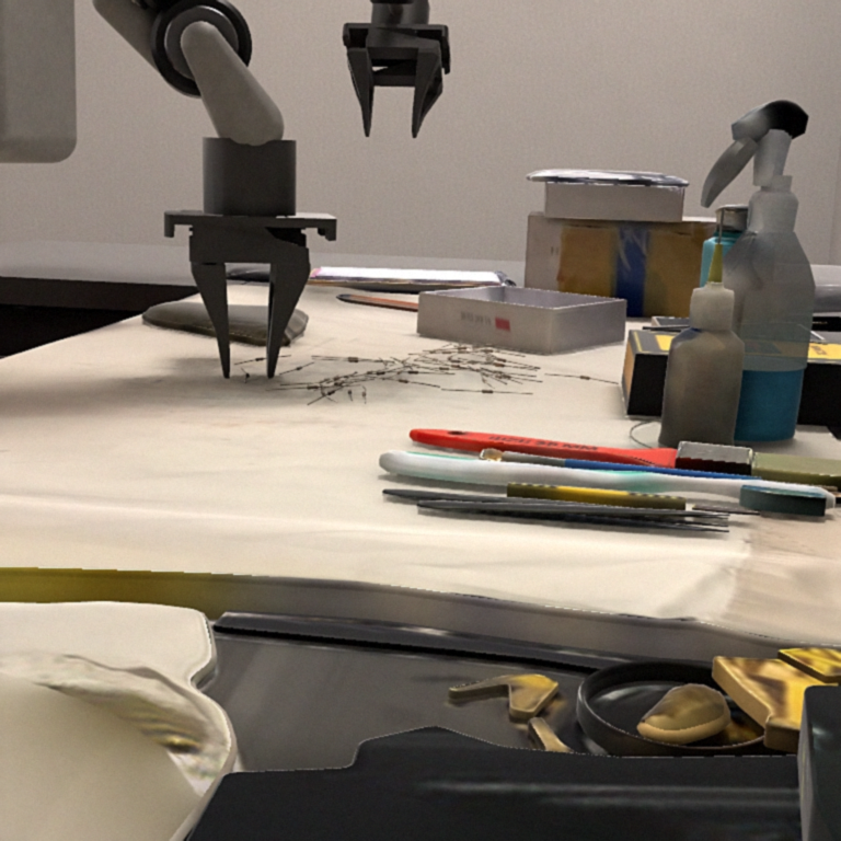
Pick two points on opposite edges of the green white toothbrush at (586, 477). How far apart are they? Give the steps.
Physical size ≈ 19.3 cm
Opposite edges: (380, 458), (835, 502)
Apparent size = sqrt((835 - 380)^2 + (502 - 458)^2) = 457 px
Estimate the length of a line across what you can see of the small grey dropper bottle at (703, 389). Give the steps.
Physical size ≈ 3.7 cm
Opposite edges: (664, 385), (739, 393)
Apparent size = sqrt((739 - 664)^2 + (393 - 385)^2) = 75 px
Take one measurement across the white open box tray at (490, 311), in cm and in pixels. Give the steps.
Physical size ≈ 16.6 cm
Opposite edges: (418, 306), (625, 330)
Apparent size = sqrt((625 - 418)^2 + (330 - 306)^2) = 208 px
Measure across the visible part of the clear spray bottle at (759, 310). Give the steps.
Physical size ≈ 17.0 cm
Opposite edges: (752, 108), (765, 441)
Apparent size = sqrt((765 - 752)^2 + (441 - 108)^2) = 333 px
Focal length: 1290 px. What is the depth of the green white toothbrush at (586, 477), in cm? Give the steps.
Distance = focal length * physical size / apparent size = 1290 * 19.3 / 457 = 54.5 cm
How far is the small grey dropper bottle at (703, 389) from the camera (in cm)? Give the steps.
Distance = focal length * physical size / apparent size = 1290 * 3.7 / 75 = 63.6 cm
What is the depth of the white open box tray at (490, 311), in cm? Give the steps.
Distance = focal length * physical size / apparent size = 1290 * 16.6 / 208 = 103.0 cm
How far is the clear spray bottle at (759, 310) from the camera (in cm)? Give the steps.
Distance = focal length * physical size / apparent size = 1290 * 17.0 / 333 = 65.9 cm
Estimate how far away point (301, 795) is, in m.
0.274
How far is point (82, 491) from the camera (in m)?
0.534
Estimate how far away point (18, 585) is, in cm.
40.8
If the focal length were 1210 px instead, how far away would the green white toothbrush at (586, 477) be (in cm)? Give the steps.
Distance = focal length * physical size / apparent size = 1210 * 19.3 / 457 = 51.1 cm
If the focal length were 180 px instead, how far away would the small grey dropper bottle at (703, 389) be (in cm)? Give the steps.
Distance = focal length * physical size / apparent size = 180 * 3.7 / 75 = 8.9 cm
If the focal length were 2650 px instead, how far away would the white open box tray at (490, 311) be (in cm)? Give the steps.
Distance = focal length * physical size / apparent size = 2650 * 16.6 / 208 = 211.5 cm
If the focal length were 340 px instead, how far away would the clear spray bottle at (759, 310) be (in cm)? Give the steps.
Distance = focal length * physical size / apparent size = 340 * 17.0 / 333 = 17.4 cm
